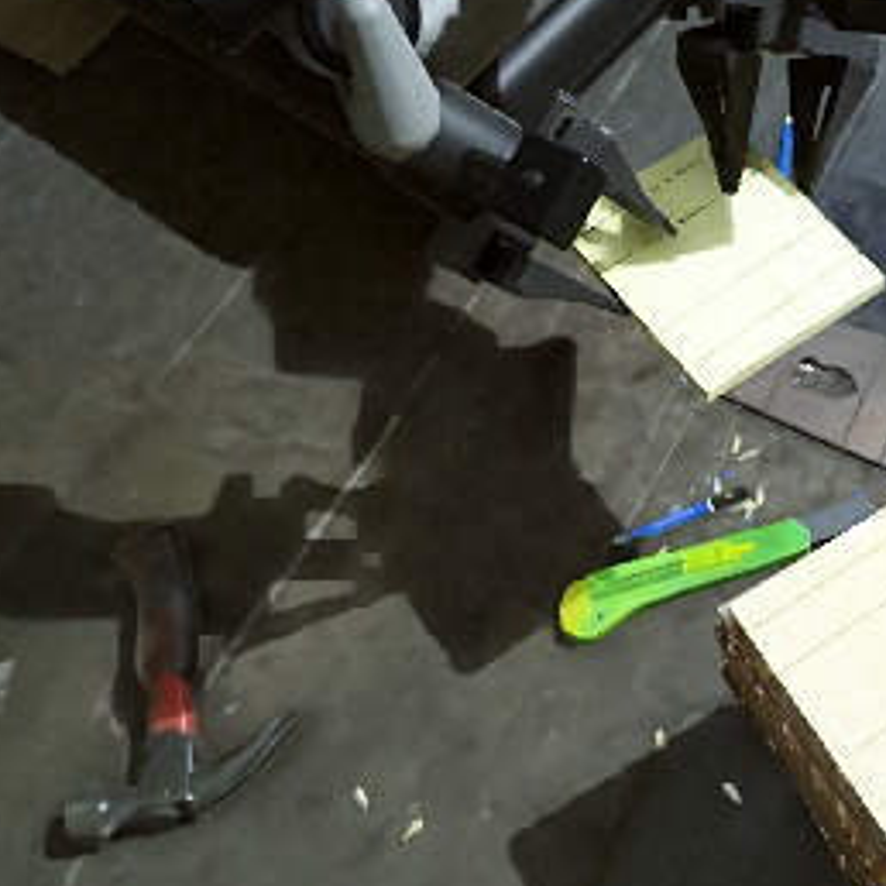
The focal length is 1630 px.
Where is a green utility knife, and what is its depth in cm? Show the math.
Pixel: (661, 575)
Edge pixels: (560, 621), (861, 498)
Size in pixels = √((861 - 560)² + (621 - 498)²) = 325 px
True size ≈ 19.8 cm
Distance from the camera = focal length · true size / size in pixels = 1630 · 19.8 / 325 = 99.3 cm
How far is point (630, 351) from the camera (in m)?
1.082
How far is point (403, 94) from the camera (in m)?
0.743
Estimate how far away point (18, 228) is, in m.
1.180
